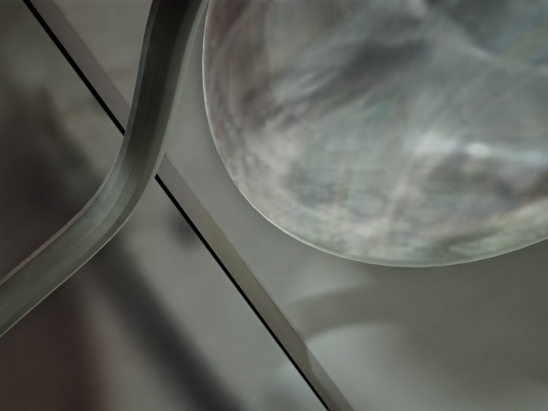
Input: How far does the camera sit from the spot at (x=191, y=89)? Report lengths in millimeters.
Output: 400
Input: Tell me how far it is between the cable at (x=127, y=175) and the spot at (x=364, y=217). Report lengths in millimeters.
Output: 52
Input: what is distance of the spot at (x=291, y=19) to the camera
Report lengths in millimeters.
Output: 353
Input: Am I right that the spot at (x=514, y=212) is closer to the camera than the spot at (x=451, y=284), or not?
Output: yes
